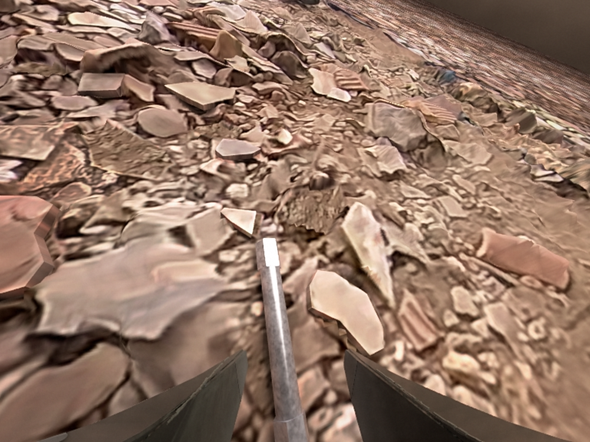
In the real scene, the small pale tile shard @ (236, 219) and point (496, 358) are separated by 25.0cm, point to point.
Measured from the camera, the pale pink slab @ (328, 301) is 13.8cm away.
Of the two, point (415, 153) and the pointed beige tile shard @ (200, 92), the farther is point (415, 153).
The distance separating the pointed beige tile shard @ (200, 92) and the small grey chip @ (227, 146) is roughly 10.5cm.
